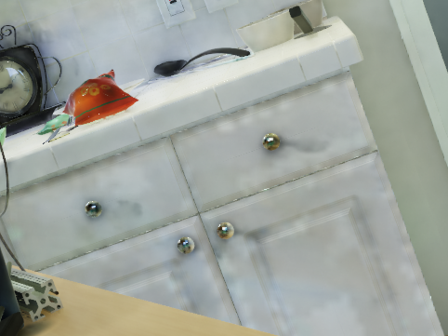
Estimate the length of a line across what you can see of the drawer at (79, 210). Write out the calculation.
Actual size: about 33.8 cm
Edges: (9, 236), (183, 174)
Apparent size = sqrt((183 - 9)^2 + (236 - 174)^2) = 185 px
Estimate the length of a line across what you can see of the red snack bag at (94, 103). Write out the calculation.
Actual size: about 10.2 cm
Edges: (74, 119), (117, 86)
Apparent size = sqrt((117 - 74)^2 + (119 - 86)^2) = 54 px
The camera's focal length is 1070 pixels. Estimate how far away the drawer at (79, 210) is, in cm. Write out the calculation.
Distance = focal length * actual size / apparent size = 1070 * 33.8 / 185 = 195.5 cm
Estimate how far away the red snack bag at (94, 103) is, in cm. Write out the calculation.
Distance = focal length * actual size / apparent size = 1070 * 10.2 / 54 = 202.1 cm
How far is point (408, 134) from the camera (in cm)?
251.9
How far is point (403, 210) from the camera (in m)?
2.543
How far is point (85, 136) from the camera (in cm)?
189.4
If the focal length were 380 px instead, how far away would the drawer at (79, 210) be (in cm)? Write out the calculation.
Distance = focal length * actual size / apparent size = 380 * 33.8 / 185 = 69.4 cm
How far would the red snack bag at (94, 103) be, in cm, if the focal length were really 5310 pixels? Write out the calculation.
Distance = focal length * actual size / apparent size = 5310 * 10.2 / 54 = 1003.0 cm
